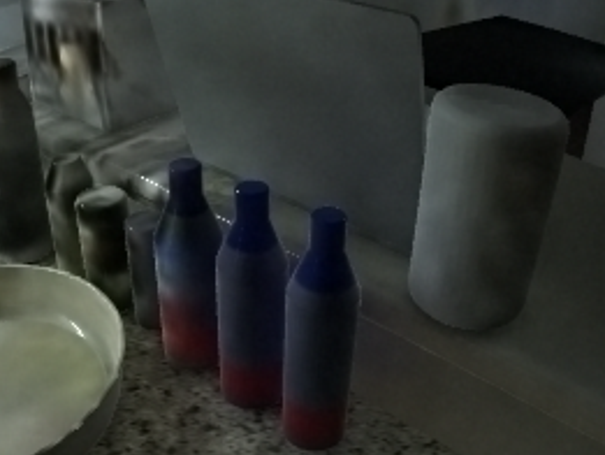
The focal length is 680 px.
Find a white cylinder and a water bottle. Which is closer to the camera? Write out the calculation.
White cylinder: at (485, 145), depth ≈ 38.9 cm
Water bottle: at (323, 409), depth ≈ 51.7 cm
Comparison: 38.9 < 51.7
Answer: white cylinder
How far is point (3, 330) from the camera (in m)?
0.65
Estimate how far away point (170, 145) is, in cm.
72.5
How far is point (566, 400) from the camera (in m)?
0.44
